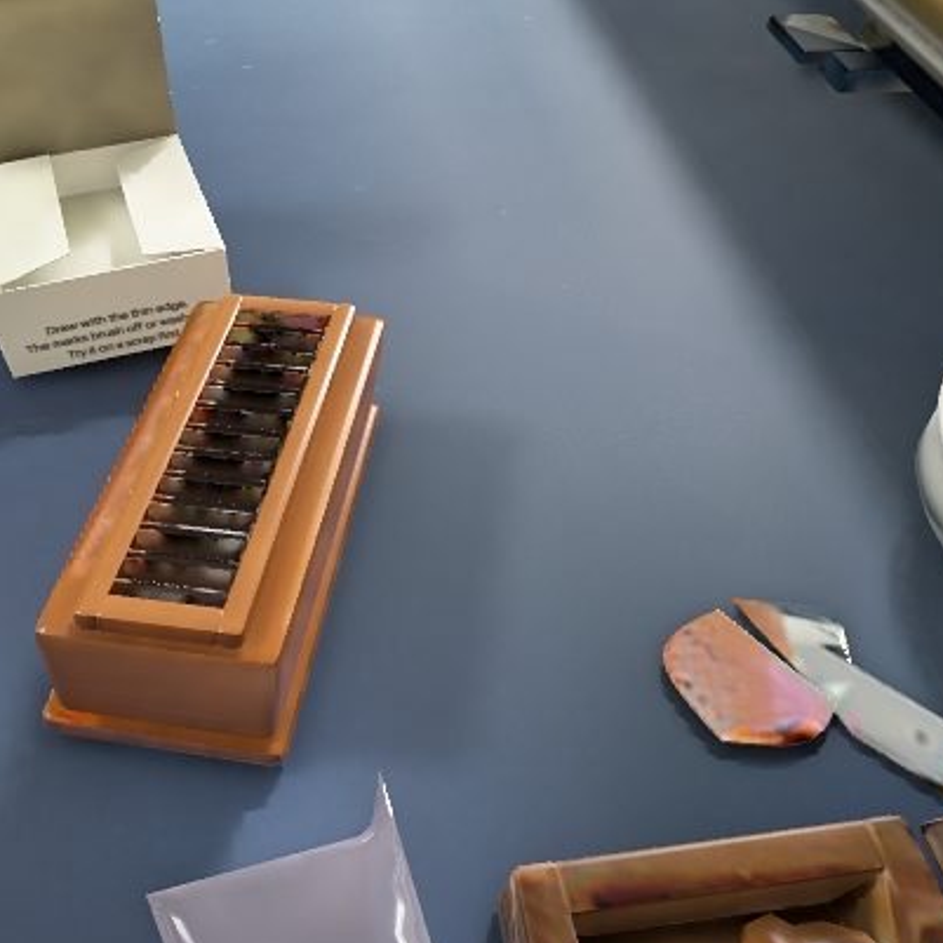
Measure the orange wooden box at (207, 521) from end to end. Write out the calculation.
Physical size ≈ 14.4 cm
Edges: (146, 747), (268, 298)
Apparent size = √((268 − 146)² + (747 − 298)²) = 465 px
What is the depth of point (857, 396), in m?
0.39
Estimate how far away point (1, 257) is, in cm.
34.4
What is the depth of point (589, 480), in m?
0.35
